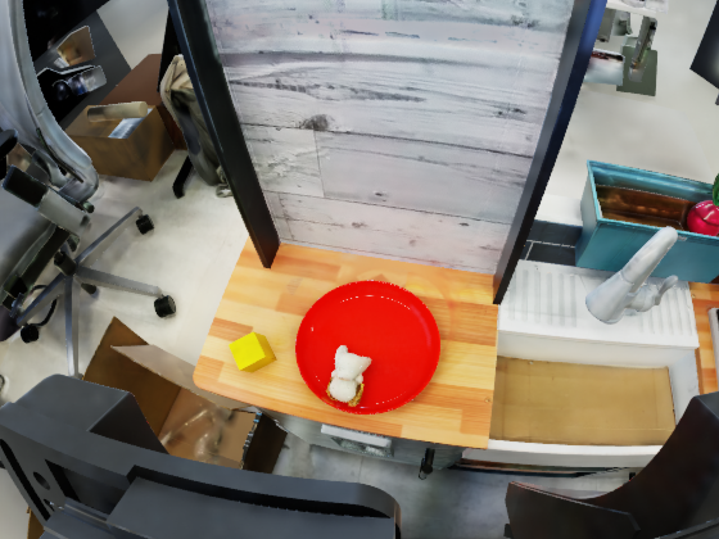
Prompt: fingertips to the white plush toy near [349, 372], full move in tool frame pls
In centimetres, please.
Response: 7.2 cm left, 14.2 cm down and 30.4 cm forward

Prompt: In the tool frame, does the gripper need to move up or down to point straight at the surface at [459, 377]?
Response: down

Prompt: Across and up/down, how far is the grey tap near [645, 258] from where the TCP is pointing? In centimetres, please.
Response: 22.8 cm right and 1.5 cm up

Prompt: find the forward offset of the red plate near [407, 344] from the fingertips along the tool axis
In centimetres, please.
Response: 37.0 cm

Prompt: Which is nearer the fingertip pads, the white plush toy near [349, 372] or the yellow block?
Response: the white plush toy

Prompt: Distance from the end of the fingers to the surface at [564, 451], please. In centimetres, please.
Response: 41.2 cm

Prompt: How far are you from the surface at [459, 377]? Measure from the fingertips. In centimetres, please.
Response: 38.4 cm

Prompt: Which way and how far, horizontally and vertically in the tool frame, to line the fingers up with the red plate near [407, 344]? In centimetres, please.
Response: 0.6 cm left and 13.9 cm down

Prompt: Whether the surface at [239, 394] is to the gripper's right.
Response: no

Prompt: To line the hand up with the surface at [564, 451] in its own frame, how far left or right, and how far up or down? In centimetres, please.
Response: 19.2 cm right and 24.8 cm down

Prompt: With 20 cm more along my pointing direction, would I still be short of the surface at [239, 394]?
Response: yes

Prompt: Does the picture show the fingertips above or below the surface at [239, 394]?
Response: below

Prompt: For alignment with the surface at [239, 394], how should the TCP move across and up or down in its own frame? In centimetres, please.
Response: 22.2 cm left and 19.1 cm down

